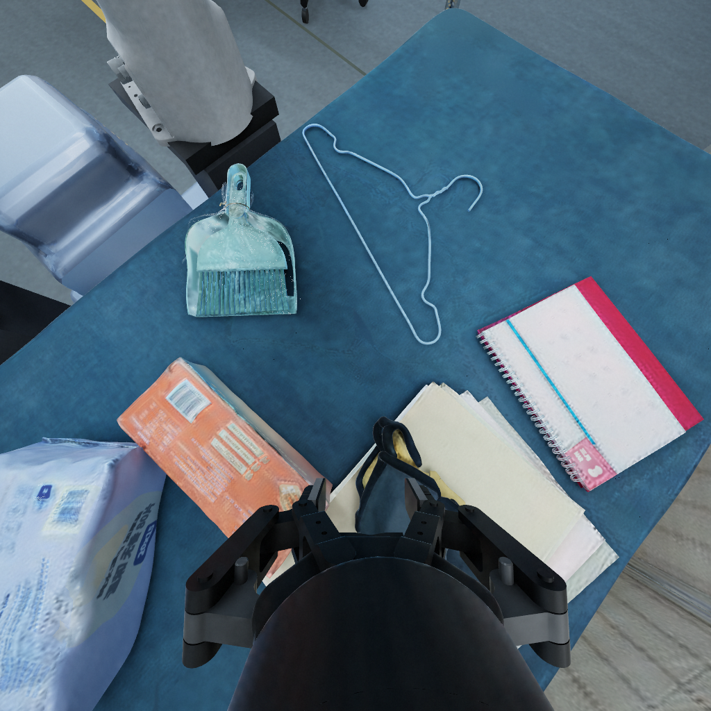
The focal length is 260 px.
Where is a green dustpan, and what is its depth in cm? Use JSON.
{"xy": [245, 276], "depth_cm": 33.3}
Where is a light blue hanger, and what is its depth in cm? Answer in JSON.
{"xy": [312, 125], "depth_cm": 40.7}
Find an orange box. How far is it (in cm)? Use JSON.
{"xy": [211, 436], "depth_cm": 26.4}
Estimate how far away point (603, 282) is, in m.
0.355
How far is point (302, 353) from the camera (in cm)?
33.7
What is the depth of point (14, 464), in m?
0.219
